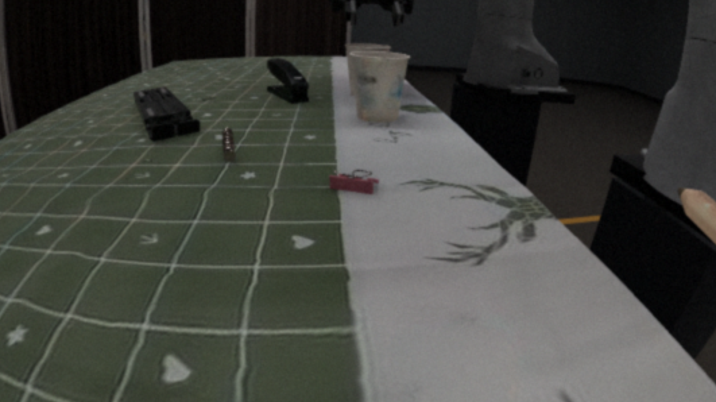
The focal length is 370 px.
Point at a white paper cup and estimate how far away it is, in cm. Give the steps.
Position in the image: (378, 93)
Edges: (354, 87), (403, 87)
Apparent size = 403 - 354 = 49 px
Physical size ≈ 5.8 cm
Depth = focal length × physical size / apparent size = 370 × 5.8 / 49 = 43.8 cm
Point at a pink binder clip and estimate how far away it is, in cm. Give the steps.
Position in the image: (368, 182)
Edges: (329, 176), (373, 183)
Apparent size = √((373 - 329)² + (183 - 176)²) = 45 px
Physical size ≈ 3.4 cm
Depth = focal length × physical size / apparent size = 370 × 3.4 / 45 = 28.0 cm
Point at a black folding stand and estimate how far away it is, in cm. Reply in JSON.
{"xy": [162, 108], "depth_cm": 39.5}
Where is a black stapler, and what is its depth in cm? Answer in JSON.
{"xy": [293, 81], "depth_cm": 49.5}
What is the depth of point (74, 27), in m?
0.710
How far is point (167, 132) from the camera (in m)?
0.334
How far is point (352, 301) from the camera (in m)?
0.162
